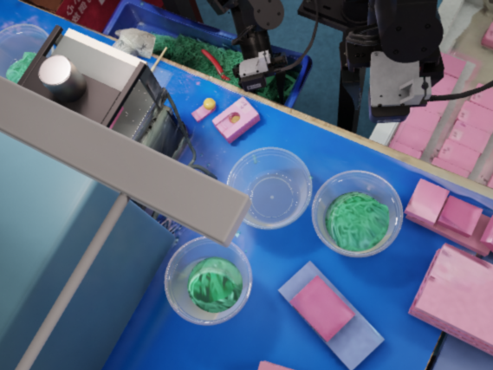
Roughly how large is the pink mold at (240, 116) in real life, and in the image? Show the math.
Actual size ≈ 7.2 cm
Edges: (220, 132), (252, 107)
Size in the image = √((252 − 220)² + (132 − 107)²) = 41 px
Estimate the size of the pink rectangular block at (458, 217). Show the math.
Actual size ≈ 5.0 cm
Edges: (452, 231), (466, 201)
Size in the image = √((466 − 452)² + (231 − 201)²) = 33 px
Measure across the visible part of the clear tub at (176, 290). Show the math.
Actual size ≈ 13.5 cm
Edges: (165, 273), (251, 290)
Size in the image = √((251 − 165)² + (290 − 273)²) = 88 px
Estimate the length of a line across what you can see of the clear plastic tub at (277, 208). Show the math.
Actual size ≈ 13.7 cm
Edges: (256, 150), (288, 225)
Size in the image = √((288 − 256)² + (225 − 150)²) = 82 px
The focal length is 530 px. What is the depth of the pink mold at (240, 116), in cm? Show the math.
Depth = focal length × actual size / size in the image = 530 × 7.2 / 41 = 93.1 cm
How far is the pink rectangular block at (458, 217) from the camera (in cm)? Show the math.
Depth = focal length × actual size / size in the image = 530 × 5.0 / 33 = 80.3 cm
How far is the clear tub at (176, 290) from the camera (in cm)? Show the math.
Depth = focal length × actual size / size in the image = 530 × 13.5 / 88 = 81.3 cm
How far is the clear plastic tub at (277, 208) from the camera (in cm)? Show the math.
Depth = focal length × actual size / size in the image = 530 × 13.7 / 82 = 88.5 cm
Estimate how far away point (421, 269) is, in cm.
83.6
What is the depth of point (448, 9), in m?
1.116
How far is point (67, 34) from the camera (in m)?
0.761
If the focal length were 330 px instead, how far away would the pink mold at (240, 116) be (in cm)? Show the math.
Depth = focal length × actual size / size in the image = 330 × 7.2 / 41 = 58.0 cm
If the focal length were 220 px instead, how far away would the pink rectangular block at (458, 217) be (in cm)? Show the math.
Depth = focal length × actual size / size in the image = 220 × 5.0 / 33 = 33.3 cm
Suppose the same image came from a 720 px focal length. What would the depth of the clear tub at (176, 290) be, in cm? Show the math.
Depth = focal length × actual size / size in the image = 720 × 13.5 / 88 = 110.5 cm
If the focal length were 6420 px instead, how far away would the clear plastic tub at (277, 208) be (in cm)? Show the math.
Depth = focal length × actual size / size in the image = 6420 × 13.7 / 82 = 1072.6 cm
